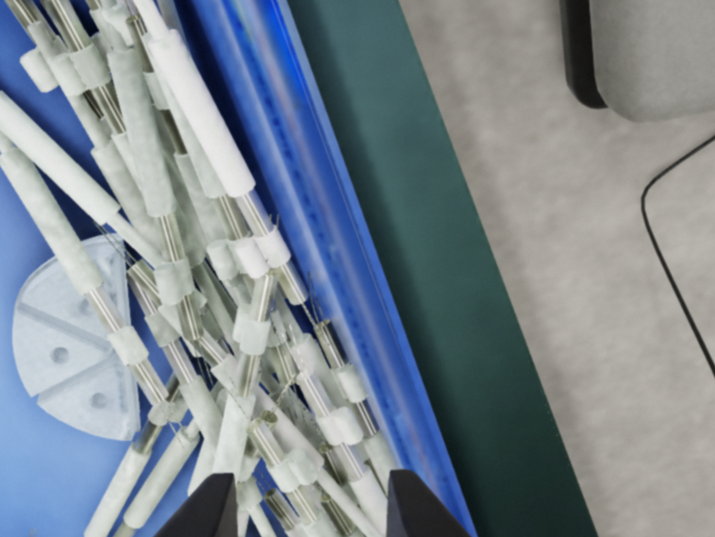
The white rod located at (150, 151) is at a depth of 5.6 inches.
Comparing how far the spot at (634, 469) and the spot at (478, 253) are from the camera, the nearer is the spot at (478, 253).
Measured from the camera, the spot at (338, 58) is 6.1 inches away.
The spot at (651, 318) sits 39.9 inches from the camera.
